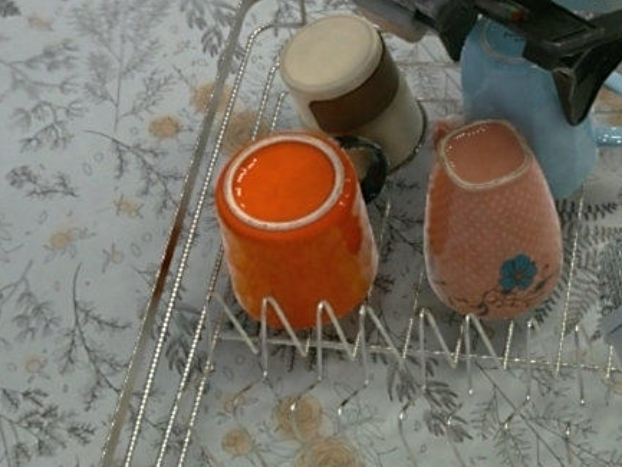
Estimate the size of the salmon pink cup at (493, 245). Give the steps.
Physical size ≈ 12.2 cm
Opposite edges: (493, 118), (493, 318)
Apparent size = 318 − 118 = 200 px
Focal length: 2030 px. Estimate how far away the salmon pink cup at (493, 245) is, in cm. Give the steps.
Depth = focal length × physical size / apparent size = 2030 × 12.2 / 200 = 123.8 cm
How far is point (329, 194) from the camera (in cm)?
116.9
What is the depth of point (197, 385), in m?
1.226
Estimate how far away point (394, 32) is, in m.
1.098
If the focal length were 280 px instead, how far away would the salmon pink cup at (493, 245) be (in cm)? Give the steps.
Depth = focal length × physical size / apparent size = 280 × 12.2 / 200 = 17.1 cm
